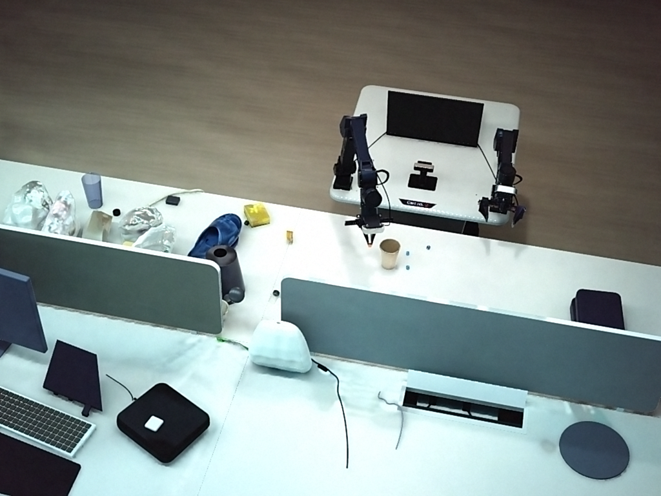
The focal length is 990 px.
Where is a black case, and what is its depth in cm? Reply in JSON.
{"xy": [169, 409], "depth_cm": 300.0}
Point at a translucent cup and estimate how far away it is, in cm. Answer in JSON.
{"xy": [90, 185], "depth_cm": 365.4}
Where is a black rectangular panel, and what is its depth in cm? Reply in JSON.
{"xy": [419, 124], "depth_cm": 403.5}
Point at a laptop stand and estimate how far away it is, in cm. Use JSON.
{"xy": [77, 363], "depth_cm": 305.4}
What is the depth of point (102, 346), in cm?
325.0
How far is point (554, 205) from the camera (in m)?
4.986
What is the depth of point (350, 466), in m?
2.935
